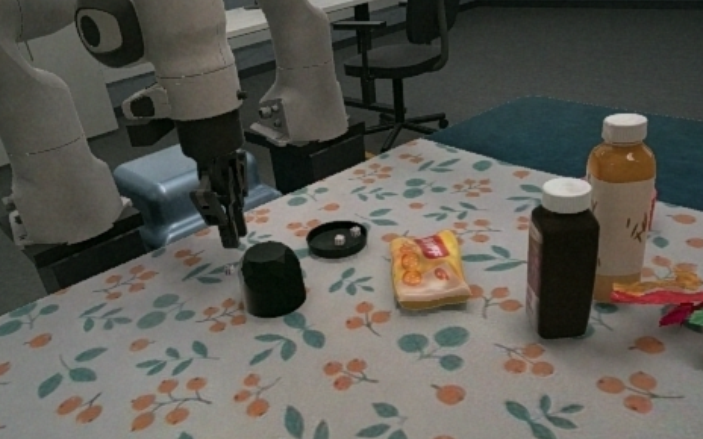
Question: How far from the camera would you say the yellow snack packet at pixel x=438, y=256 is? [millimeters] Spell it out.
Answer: Six hundred ninety-four millimetres.

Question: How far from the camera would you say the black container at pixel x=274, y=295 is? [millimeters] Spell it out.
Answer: Six hundred fifty-one millimetres.

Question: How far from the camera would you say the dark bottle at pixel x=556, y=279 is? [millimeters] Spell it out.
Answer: Five hundred forty-five millimetres.

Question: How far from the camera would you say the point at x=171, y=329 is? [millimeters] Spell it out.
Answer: Six hundred sixty-two millimetres.

